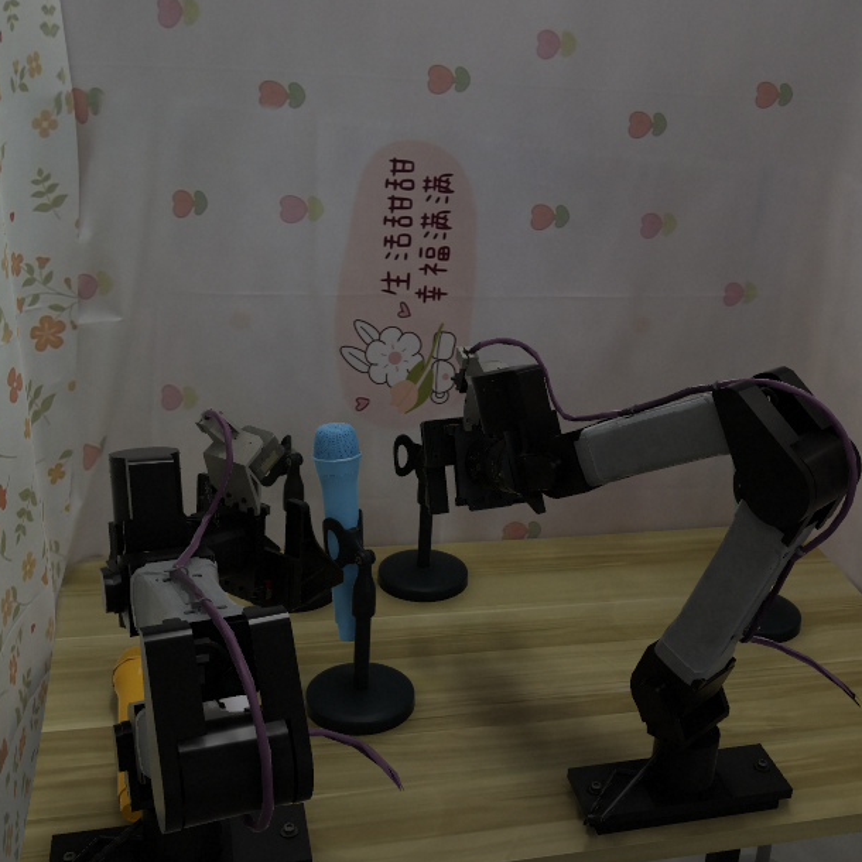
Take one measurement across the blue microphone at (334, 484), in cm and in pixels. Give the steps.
Physical span ≈ 9.7 cm
Endpoints: (333, 518), (337, 422)
Apparent span = √((337 - 333)² + (518 - 422)²) = 96 px
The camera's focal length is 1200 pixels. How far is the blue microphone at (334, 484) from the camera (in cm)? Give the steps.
Depth = focal length · physical span / apparent span = 1200 · 9.7 / 96 = 121.2 cm
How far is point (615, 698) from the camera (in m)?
1.329
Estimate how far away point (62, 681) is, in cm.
125.8
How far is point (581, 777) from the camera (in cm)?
115.8
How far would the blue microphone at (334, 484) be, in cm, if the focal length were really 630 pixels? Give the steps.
Depth = focal length · physical span / apparent span = 630 · 9.7 / 96 = 63.7 cm
